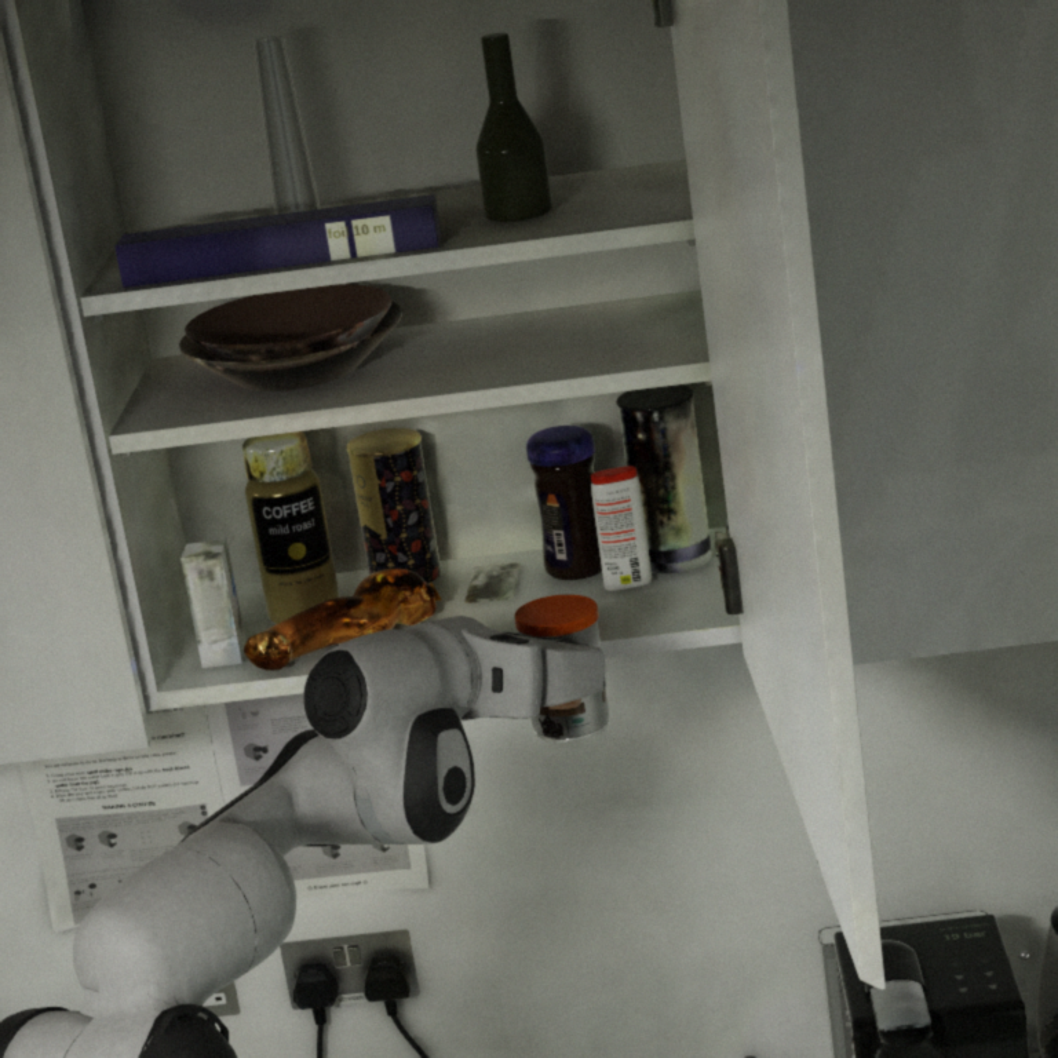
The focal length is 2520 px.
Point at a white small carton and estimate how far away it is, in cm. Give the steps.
Position in the image: (211, 565)
Edges: (198, 502), (224, 665)
Size in the image = √((224 - 198)² + (665 - 502)²) = 165 px
Physical size ≈ 16.0 cm
Distance from the camera = focal length × physical size / size in the image = 2520 × 16.0 / 165 = 244.4 cm
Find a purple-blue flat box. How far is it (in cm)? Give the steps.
Position in the image: (205, 252)
Edges: (117, 261), (439, 220)
Size in the image = √((439 - 117)² + (261 - 220)²) = 325 px
Physical size ≈ 29.6 cm
Distance from the camera = focal length × physical size / size in the image = 2520 × 29.6 / 325 = 229.5 cm
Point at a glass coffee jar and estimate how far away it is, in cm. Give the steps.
Position in the image: (284, 504)
Edges: (256, 552), (329, 539)
Size in the image = √((329 - 256)² + (552 - 539)²) = 74 px
Physical size ≈ 7.4 cm
Distance from the camera = focal length × physical size / size in the image = 2520 × 7.4 / 74 = 252.0 cm
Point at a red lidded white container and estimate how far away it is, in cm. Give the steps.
Position in the image: (613, 542)
Edges: (612, 468), (629, 588)
Size in the image = √((629 - 612)² + (588 - 468)²) = 121 px
Physical size ≈ 12.2 cm
Distance from the camera = focal length × physical size / size in the image = 2520 × 12.2 / 121 = 254.1 cm
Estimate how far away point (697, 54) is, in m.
1.976
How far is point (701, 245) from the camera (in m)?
2.179
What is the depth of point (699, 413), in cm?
256.6
